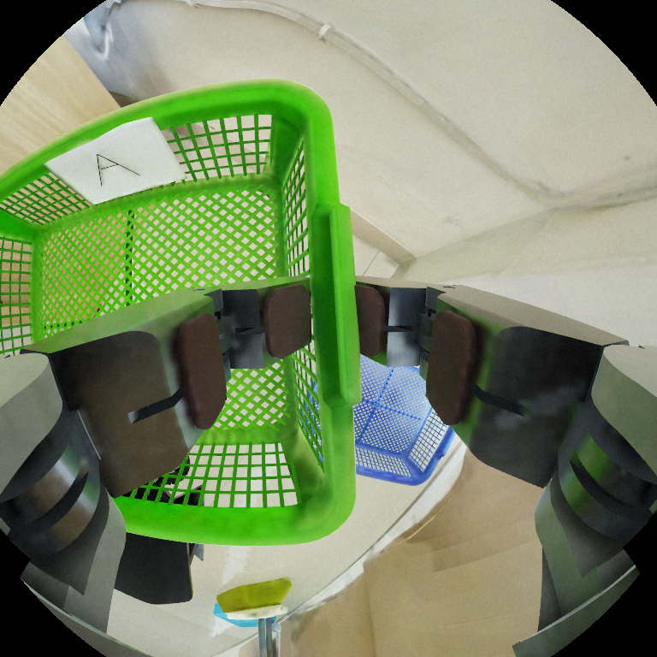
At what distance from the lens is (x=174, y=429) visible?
5.3 cm

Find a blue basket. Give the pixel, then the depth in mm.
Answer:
(416, 476), 542 mm

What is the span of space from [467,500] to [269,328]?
0.64 metres

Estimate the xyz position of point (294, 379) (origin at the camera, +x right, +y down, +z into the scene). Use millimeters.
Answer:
(-26, 39, 206)

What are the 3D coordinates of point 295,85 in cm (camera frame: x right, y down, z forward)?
(-1.8, -13.4, 10.8)

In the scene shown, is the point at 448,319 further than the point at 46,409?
Yes

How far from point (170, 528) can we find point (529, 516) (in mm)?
532

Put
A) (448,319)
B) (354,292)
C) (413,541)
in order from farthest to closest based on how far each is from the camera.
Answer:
(413,541)
(354,292)
(448,319)

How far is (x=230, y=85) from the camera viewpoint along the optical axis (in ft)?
0.34

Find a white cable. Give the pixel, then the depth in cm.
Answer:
[406,91], 16.4 cm

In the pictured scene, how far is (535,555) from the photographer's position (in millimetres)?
237

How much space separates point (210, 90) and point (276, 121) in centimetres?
4.8

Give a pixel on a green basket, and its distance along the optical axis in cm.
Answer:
[115,153], 12.0 cm

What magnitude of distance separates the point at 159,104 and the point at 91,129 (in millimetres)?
53

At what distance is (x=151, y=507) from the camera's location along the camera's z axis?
4.96 inches

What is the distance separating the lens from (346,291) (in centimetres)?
11.7

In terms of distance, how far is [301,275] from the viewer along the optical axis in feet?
0.50

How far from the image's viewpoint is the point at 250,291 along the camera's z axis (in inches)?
3.93

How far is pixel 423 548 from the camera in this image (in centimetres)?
47.2

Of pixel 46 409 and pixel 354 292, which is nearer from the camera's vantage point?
pixel 46 409
